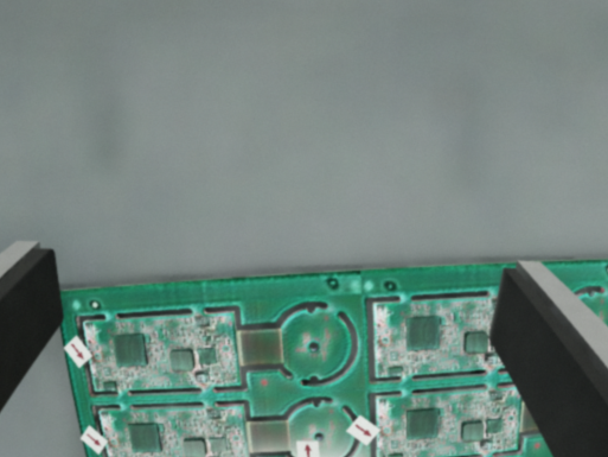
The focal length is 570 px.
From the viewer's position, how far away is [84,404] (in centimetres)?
11.8

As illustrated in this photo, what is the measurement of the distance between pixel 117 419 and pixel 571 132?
0.12 meters

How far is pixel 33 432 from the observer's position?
12.2 centimetres

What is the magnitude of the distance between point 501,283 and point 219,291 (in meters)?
0.06

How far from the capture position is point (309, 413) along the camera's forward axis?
118mm

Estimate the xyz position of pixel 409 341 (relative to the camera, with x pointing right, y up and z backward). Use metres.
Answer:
(0.022, -0.023, -0.116)

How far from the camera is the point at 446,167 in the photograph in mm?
115

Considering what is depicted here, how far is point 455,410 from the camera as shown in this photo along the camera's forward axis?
0.12 meters

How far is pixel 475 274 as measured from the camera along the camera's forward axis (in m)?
0.12

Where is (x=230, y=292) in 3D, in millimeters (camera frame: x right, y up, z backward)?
(-15, -13, -116)

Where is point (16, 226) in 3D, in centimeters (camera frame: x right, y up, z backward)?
(-6.5, 0.2, -11.7)

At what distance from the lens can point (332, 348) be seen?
0.12 metres

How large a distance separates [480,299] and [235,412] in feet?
0.19

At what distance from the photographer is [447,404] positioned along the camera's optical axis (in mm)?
118

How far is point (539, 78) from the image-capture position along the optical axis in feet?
0.37

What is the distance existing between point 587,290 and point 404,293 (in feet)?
0.14

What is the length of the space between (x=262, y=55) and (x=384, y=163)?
3.3cm
